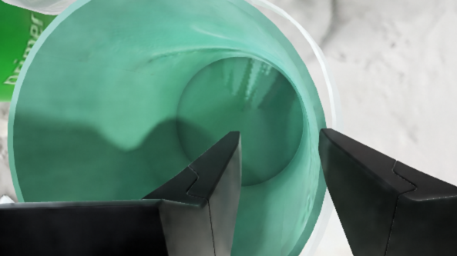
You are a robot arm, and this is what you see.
(1) Is the fingertip distance to pixel (x=243, y=254) shorter than 23 cm?
Solution: Yes
(2) Is the fingertip distance to pixel (x=310, y=191) shorter than 2.4 cm?
Solution: No
(3) Is the fingertip distance to pixel (x=203, y=121) shorter than 10 cm?
Solution: No
